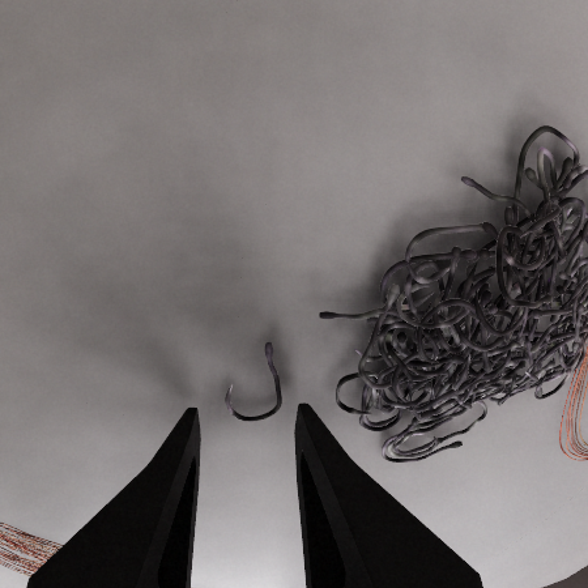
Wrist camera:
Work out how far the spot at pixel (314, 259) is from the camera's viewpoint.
98 mm
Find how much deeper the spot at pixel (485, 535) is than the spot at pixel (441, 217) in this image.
129 mm
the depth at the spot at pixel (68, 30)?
60 mm
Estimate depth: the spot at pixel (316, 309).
106 mm
